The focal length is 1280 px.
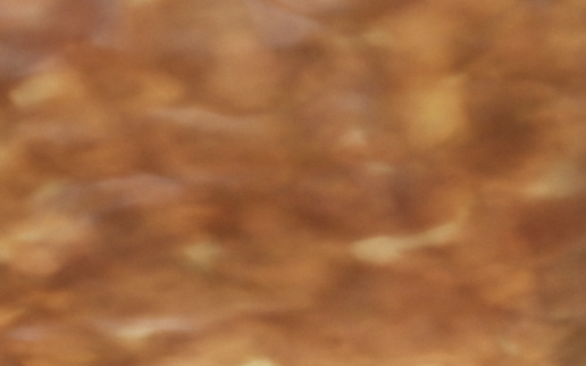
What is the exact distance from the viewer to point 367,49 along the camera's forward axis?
88mm

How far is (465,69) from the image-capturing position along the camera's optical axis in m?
0.089

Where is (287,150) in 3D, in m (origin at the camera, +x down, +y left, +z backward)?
(-0.002, 0.000, -0.092)

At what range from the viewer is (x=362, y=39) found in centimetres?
8.8

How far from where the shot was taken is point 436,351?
10.2cm

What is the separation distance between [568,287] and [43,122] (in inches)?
1.64

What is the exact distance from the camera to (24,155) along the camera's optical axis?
9.4 centimetres

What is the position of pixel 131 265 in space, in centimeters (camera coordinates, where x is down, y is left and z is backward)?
(0.6, 1.2, -9.8)

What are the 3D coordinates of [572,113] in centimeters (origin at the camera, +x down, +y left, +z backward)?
(-0.5, -2.0, -9.0)

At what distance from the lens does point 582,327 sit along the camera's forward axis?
0.330 feet

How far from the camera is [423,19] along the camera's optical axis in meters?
0.087

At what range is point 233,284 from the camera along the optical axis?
0.325 ft

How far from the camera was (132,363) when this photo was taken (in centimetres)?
10.4
